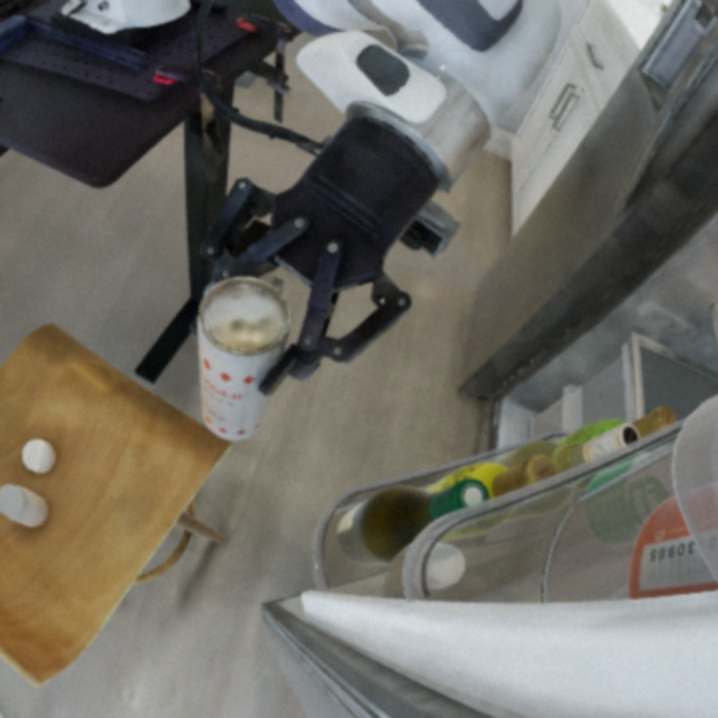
Of the dark rectangular block seen at 13,26 and point 625,173, the one with the larger depth is point 625,173.
Comparing how far point 407,220 and point 685,350 are from the camera, the farther is point 685,350.
From the viewpoint of this photo, the wooden chair seen at 122,462 is 56.9 centimeters away.
Point 20,627 has a depth from the camera of 40.5 centimeters.
In the real scene, the wooden chair seen at 122,462 and the dark rectangular block seen at 13,26 are separated by 74.2 centimeters, point to point.
Point 518,308 and point 380,436 differ in depth, and the closer of them is point 518,308.
